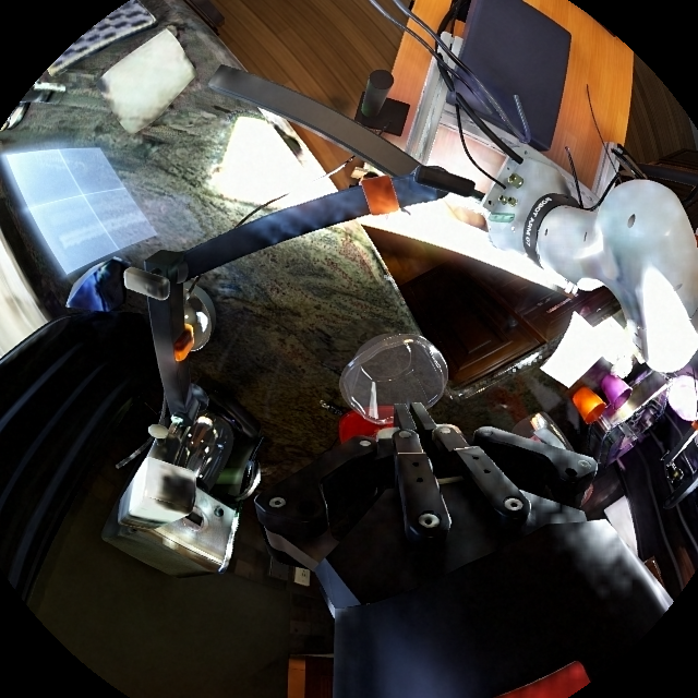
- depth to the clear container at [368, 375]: 54.8 cm
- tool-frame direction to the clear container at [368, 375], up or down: down
